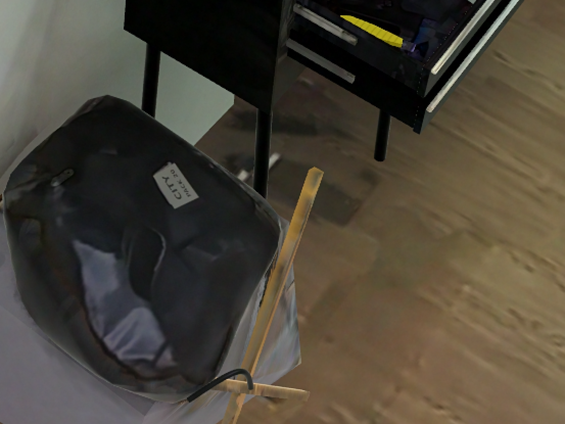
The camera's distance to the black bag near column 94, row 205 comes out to 236 centimetres.
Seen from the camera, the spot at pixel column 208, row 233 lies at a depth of 240 centimetres.
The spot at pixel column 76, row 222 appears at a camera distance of 235 centimetres.
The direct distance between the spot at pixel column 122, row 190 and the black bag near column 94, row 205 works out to 4 centimetres.
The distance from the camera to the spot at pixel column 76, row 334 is 228 centimetres.
